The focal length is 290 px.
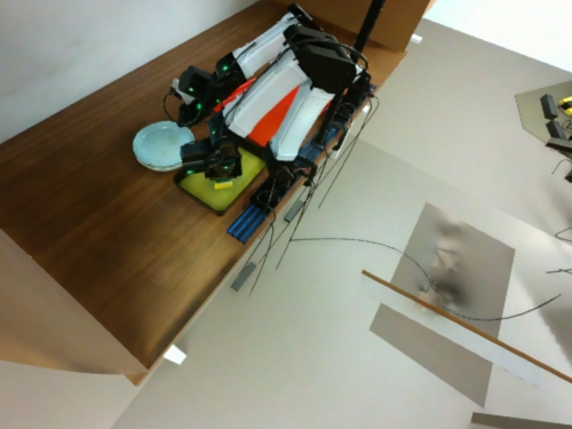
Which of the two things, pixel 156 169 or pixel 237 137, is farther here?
pixel 156 169

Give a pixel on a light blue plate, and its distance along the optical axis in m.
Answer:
(155, 152), 0.835 m

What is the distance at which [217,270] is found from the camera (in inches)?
27.88

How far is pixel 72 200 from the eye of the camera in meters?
0.72

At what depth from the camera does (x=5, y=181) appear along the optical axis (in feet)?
2.35

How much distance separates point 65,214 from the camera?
702mm

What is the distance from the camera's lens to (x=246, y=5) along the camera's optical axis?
1426mm

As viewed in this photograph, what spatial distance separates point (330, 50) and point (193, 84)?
380 mm

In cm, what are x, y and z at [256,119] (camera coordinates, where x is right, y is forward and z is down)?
(-6.5, 56.9, -19.2)

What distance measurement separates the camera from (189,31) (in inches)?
46.88

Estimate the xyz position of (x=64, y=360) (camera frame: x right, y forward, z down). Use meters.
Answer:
(-0.242, 0.283, 0.158)

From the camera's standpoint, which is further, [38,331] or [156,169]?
[156,169]

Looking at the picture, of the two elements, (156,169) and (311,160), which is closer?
(156,169)

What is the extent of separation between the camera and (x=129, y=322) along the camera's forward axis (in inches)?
23.91

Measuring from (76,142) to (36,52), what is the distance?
10.41 inches

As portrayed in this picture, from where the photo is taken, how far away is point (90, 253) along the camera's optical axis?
66.5 cm

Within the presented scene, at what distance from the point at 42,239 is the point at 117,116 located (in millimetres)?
479

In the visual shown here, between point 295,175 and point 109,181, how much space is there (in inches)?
21.54
